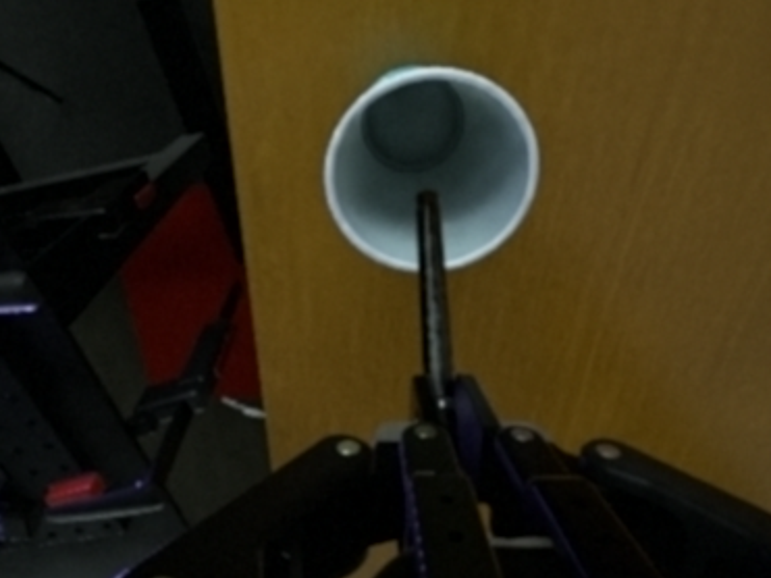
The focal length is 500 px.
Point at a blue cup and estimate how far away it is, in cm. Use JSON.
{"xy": [483, 150], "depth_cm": 28.9}
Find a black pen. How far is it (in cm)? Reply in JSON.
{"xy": [429, 217], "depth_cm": 19.8}
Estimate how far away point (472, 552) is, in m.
0.077
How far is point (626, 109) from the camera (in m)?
0.338
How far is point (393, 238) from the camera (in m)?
0.265
